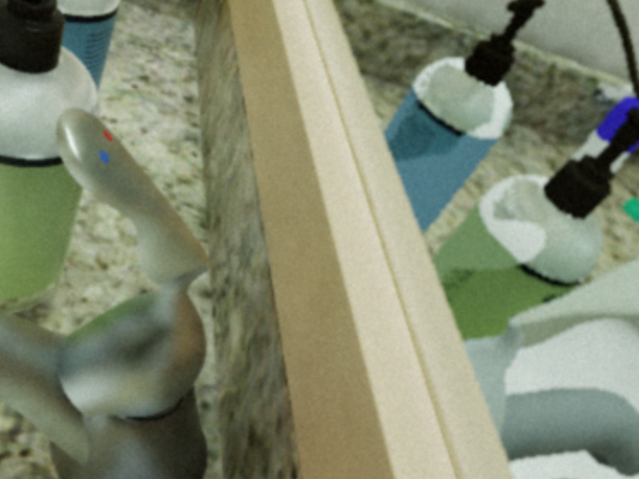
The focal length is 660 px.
How much distance separates the camera from point (52, 166), in centimeters?

25.4cm

Give me the depth of point (491, 188). (in centimeters)

19.6cm

Give me the range from the camera to point (381, 228). (in centimeters)

24.8cm

How far from the camera would you say point (595, 74) is, in centimeters?

17.0cm

